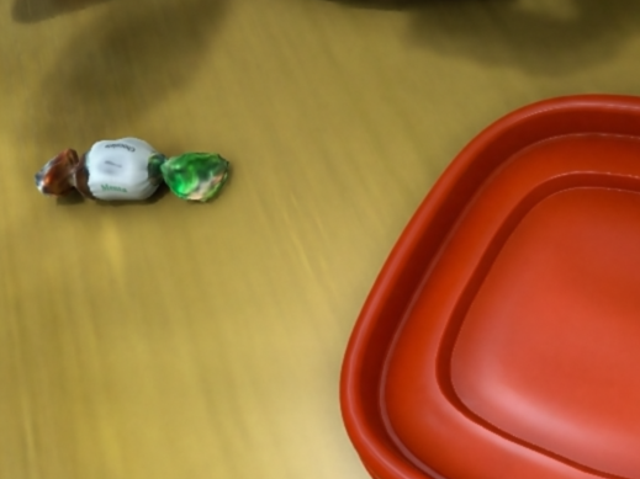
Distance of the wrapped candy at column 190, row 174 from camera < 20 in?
yes
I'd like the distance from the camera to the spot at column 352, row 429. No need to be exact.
about 9 in
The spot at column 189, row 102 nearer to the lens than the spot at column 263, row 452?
no
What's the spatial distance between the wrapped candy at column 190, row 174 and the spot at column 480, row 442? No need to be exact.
about 5 in
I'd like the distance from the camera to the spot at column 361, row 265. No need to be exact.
about 10 in
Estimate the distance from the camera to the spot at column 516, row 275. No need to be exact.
about 9 in
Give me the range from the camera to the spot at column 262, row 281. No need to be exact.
about 11 in
